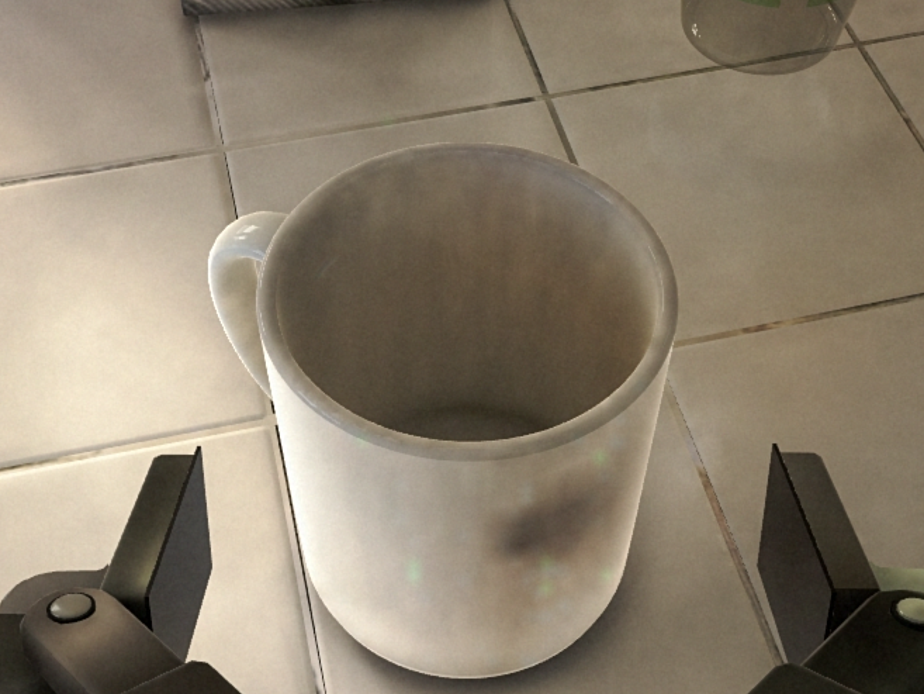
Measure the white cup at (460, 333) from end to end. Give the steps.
Real size: about 12.0 cm
Edges: (396, 150), (570, 644)
Size in the image = sqrt((570 - 396)^2 + (644 - 150)^2) = 524 px
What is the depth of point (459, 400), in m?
0.364
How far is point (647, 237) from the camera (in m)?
0.278
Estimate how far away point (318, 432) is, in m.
0.260
